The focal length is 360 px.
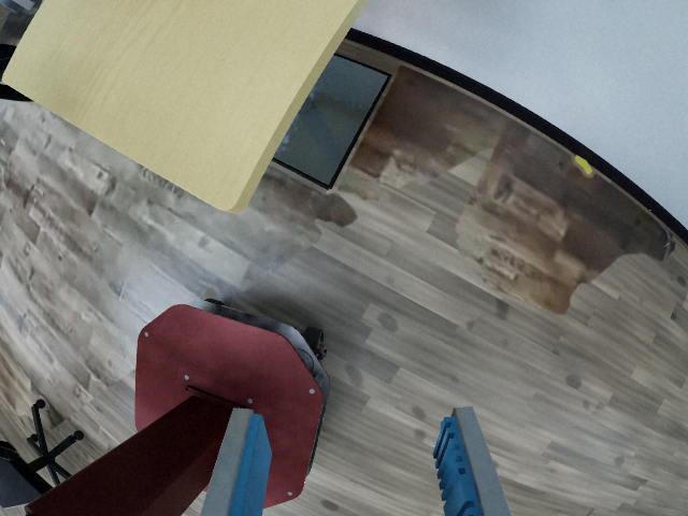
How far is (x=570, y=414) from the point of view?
0.960 meters

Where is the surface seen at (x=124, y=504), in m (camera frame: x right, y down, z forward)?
(-0.326, 0.366, 0.369)

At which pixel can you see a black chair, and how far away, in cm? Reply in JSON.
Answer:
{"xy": [16, 471], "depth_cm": 77.7}

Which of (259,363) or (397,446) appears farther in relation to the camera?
(397,446)

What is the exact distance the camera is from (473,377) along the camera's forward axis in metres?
1.008

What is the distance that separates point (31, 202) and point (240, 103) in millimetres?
1720

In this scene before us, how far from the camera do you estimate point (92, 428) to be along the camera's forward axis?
4.018 ft

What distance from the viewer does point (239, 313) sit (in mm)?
872

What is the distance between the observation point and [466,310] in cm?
101.0

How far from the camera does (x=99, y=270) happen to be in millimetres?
1190

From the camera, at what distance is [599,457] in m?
0.938

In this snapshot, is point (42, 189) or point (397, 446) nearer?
point (397, 446)

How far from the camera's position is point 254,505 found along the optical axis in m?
0.076

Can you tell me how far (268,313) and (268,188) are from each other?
390mm

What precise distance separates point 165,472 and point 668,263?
155.8 centimetres

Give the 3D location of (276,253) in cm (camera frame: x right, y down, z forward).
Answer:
(-20.7, -1.5, 108.5)

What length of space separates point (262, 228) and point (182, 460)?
72.7 centimetres
